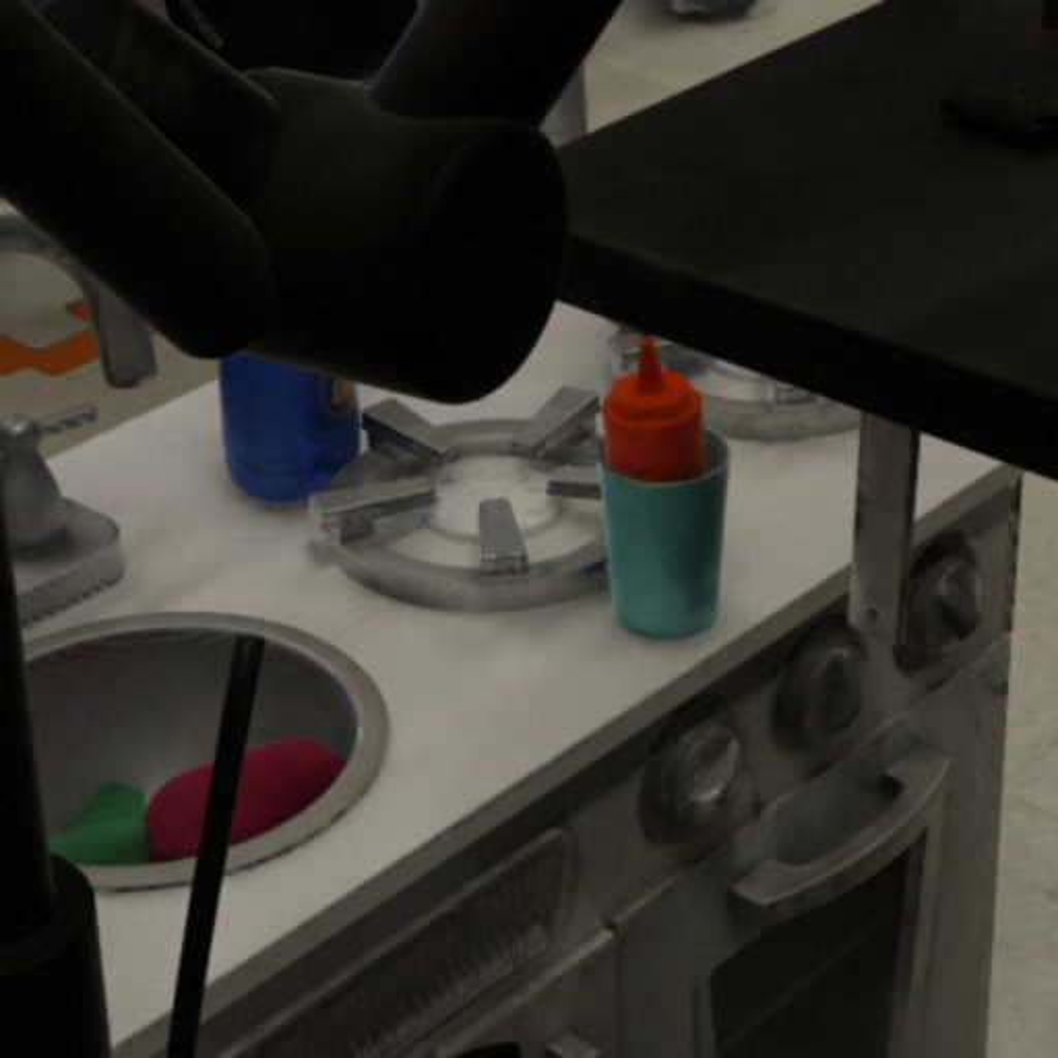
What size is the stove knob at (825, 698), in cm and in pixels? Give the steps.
True size ≈ 3.9 cm
Edges: (812, 739), (845, 642)
Size in pixels = sqrt((845 - 812)^2 + (739 - 642)^2) = 102 px
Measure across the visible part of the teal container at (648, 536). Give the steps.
True size ≈ 4.2 cm
Edges: (605, 541), (722, 529)
Size in pixels = sqrt((722 - 605)^2 + (541 - 529)^2) = 118 px
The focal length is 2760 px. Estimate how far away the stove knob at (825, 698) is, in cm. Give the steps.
Depth = focal length * true size / size in pixels = 2760 * 3.9 / 102 = 105.5 cm
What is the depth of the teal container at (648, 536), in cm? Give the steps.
Depth = focal length * true size / size in pixels = 2760 * 4.2 / 118 = 98.2 cm
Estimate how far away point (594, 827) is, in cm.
97.3
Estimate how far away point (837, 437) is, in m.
1.118
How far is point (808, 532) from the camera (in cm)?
105.3
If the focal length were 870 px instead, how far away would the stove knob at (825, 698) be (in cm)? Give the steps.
Depth = focal length * true size / size in pixels = 870 * 3.9 / 102 = 33.3 cm
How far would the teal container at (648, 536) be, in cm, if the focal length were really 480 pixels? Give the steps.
Depth = focal length * true size / size in pixels = 480 * 4.2 / 118 = 17.1 cm
